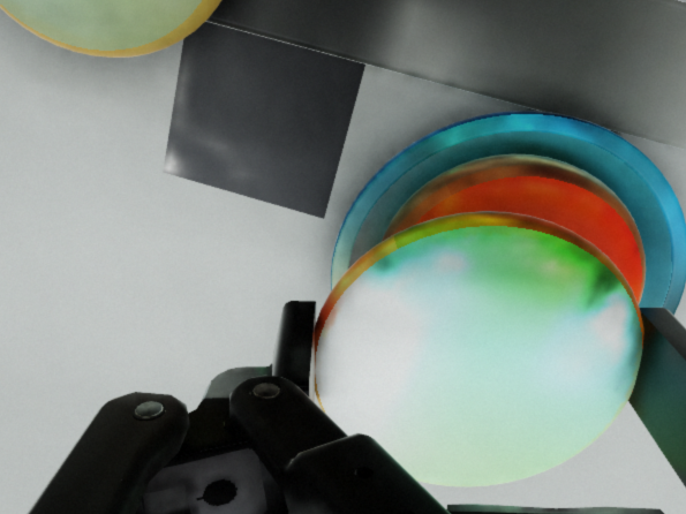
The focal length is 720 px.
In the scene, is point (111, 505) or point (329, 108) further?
point (329, 108)

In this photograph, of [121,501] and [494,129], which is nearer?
[121,501]

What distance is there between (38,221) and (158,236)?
0.034 meters

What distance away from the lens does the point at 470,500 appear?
252 mm

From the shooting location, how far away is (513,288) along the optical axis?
14.5cm

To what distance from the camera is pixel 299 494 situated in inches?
3.76

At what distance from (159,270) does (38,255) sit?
0.116 ft

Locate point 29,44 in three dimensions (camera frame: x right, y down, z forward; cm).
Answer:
(-8.1, -5.5, 18.3)

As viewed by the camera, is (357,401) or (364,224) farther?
(364,224)

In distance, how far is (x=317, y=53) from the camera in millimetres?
184

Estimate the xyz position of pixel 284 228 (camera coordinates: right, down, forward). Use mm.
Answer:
(-17, -8, 206)

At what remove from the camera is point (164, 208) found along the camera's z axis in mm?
203

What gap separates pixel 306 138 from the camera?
0.637 feet

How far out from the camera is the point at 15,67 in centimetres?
18.6

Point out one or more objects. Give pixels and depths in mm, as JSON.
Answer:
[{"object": "iridescent white disc", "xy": [529, 349], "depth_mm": 152}]

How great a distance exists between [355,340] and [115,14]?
0.293ft

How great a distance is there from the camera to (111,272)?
0.213 m

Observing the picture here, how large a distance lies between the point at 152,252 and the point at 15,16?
7.4 centimetres
